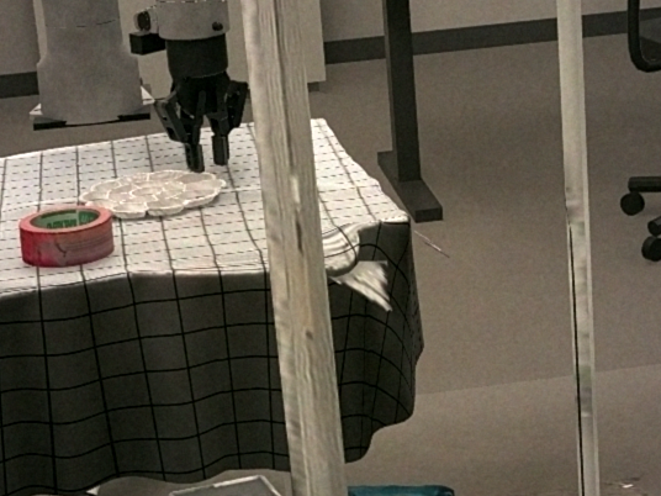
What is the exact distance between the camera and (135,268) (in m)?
2.042

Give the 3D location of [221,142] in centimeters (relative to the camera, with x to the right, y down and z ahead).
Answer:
(-13.8, -13.3, 236.0)

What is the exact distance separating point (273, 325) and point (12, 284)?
0.286m

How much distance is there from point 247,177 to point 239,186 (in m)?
0.046

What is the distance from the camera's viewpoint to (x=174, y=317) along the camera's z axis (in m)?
2.031

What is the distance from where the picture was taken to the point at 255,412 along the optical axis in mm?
2078

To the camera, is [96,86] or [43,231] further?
[96,86]

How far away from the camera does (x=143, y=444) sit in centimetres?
207.1

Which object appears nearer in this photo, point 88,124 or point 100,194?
point 100,194

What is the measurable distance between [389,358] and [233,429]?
0.194 meters

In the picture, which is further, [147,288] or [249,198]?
[249,198]

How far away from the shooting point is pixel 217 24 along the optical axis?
227.0 cm

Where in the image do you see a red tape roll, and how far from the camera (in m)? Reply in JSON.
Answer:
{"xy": [54, 235], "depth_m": 2.064}

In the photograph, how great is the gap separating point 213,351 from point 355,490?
1.048m

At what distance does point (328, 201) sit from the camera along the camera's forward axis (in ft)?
7.341

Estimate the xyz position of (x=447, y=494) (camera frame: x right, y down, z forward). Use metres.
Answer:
(0.189, 0.399, 3.015)

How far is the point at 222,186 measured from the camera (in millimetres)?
2301

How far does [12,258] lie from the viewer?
212.4 centimetres

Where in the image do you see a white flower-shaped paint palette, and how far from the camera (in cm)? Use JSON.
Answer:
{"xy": [162, 183], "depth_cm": 235.2}
